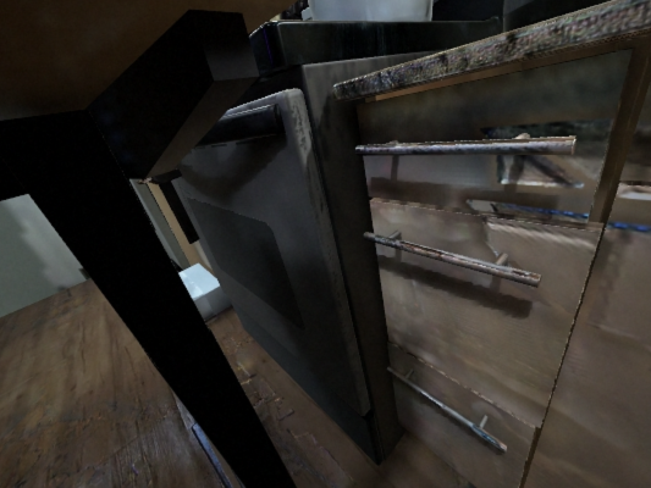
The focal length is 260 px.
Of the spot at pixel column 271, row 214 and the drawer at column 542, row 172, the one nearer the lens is the drawer at column 542, row 172.
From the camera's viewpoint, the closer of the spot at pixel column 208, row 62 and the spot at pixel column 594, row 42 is the spot at pixel column 208, row 62.
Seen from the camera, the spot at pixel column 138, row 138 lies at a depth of 17 cm.
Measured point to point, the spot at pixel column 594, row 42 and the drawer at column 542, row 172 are 10 cm apart.
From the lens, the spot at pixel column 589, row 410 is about 29 cm away.
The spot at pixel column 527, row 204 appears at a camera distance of 24 cm.
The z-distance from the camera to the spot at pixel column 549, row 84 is 19 cm.
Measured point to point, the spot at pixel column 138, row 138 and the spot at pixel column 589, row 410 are 49 cm apart.
